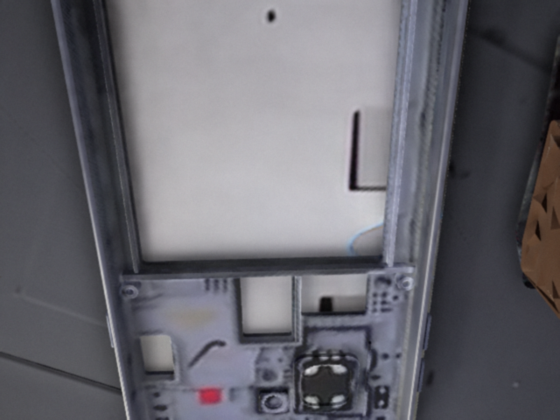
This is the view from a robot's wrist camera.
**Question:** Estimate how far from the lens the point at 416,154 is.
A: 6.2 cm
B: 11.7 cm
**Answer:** B

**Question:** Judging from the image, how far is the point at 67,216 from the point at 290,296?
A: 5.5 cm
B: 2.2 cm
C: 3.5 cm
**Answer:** A

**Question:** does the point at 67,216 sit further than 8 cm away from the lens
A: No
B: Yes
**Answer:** B

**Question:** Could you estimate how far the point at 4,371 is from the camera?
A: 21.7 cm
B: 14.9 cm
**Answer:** B

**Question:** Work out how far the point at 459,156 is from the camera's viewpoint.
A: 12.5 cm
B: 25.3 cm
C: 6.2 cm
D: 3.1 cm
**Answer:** A

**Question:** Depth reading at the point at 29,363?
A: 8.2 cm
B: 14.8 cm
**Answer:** B

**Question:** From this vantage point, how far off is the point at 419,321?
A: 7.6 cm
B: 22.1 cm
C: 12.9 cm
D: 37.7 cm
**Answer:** C

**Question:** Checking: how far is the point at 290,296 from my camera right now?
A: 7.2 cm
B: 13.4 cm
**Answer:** B

